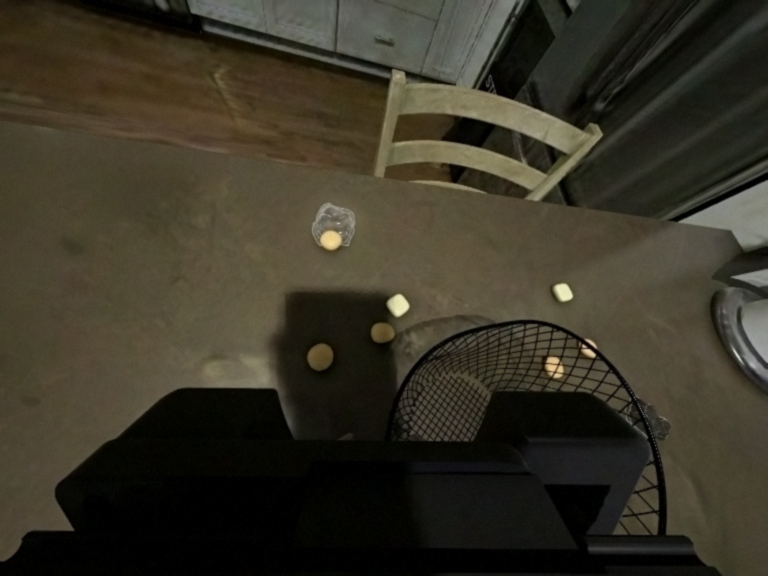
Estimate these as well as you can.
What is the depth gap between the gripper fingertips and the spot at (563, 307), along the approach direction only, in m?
0.217m

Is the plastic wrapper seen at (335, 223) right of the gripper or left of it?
left

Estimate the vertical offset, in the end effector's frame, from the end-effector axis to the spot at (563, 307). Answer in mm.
14mm down

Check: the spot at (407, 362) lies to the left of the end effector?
nope

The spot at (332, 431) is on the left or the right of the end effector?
left

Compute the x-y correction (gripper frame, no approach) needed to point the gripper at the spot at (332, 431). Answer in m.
0.046m to the left; 0.073m down

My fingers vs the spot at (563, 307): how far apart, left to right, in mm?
248mm to the right

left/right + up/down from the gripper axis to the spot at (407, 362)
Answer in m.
0.026m to the right; 0.037m down

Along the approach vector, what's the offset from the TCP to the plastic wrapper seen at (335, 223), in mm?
206mm

